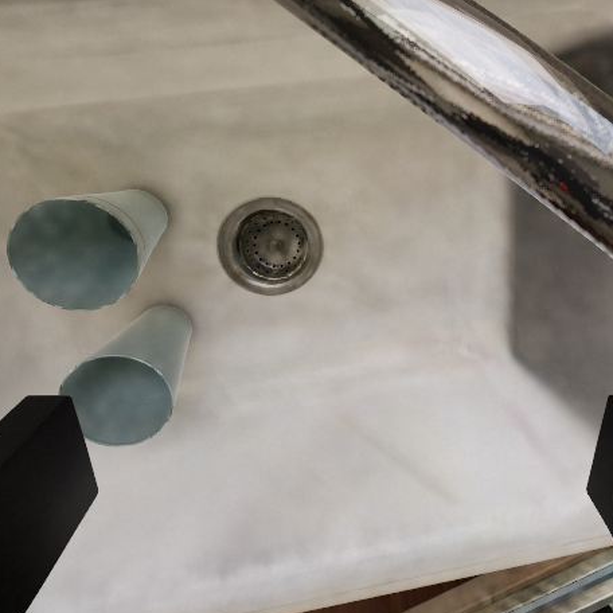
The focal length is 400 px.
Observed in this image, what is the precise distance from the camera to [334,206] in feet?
1.38

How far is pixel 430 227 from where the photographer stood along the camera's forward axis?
428 millimetres

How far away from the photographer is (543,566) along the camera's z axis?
0.52 m

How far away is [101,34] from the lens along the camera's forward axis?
0.19m

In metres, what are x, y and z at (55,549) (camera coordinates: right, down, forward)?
(-0.036, 0.034, 0.072)

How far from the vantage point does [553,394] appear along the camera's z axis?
0.38m

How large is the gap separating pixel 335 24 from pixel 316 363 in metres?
0.43

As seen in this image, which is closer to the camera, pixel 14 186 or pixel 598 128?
pixel 598 128

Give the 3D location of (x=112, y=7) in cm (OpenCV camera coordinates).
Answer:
(-9.3, -14.8, 18.3)

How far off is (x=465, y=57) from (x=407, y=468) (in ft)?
1.24

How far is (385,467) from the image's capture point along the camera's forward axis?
0.40 metres

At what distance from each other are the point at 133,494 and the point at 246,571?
0.14 m

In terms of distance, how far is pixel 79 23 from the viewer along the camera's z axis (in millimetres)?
189

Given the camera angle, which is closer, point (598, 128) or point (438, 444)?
point (598, 128)

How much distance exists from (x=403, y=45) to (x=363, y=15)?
0.045ft

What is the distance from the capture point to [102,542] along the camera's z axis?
0.40 m

